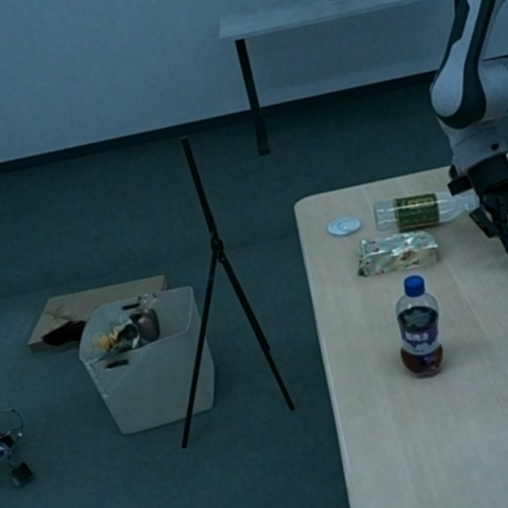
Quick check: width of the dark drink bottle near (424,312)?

Somewhere near 5 cm.

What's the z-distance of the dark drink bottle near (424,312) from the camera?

Approximately 85 cm.

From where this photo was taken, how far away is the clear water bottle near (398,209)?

I'd estimate 126 cm.

